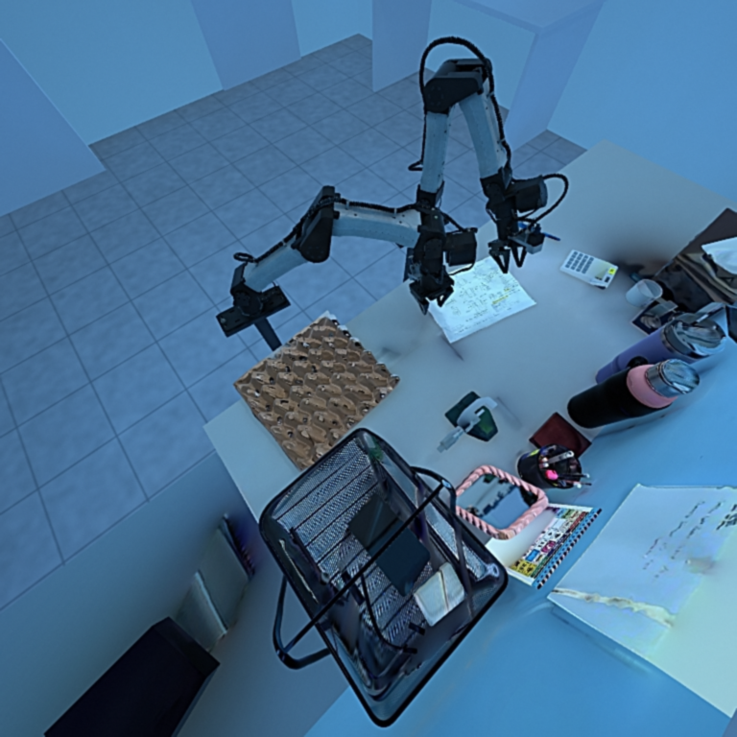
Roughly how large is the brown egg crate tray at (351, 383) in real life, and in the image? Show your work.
Real size: about 32.5 cm
Opposite edges: (266, 428), (365, 349)
Size in the image = sqrt((365 - 266)^2 + (428 - 349)^2) = 127 px
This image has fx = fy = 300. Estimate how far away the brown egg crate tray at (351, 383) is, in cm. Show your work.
Depth = focal length * real size / size in the image = 300 * 32.5 / 127 = 76.8 cm
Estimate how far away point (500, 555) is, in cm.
56.8
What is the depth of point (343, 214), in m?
0.58
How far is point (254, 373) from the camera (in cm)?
76.9
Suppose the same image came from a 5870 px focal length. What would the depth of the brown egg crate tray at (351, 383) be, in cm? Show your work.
Depth = focal length * real size / size in the image = 5870 * 32.5 / 127 = 1502.2 cm
